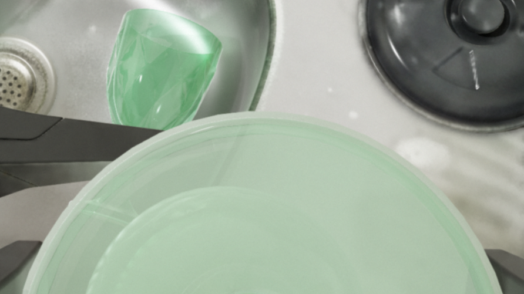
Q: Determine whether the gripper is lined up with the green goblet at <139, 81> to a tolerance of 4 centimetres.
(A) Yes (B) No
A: (B)
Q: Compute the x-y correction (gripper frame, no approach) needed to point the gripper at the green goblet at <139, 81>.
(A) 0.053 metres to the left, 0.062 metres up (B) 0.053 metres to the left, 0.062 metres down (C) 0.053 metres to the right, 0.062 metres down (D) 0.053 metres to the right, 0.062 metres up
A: (B)
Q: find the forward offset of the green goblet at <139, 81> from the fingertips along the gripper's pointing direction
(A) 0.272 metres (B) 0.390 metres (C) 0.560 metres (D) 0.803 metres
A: (B)
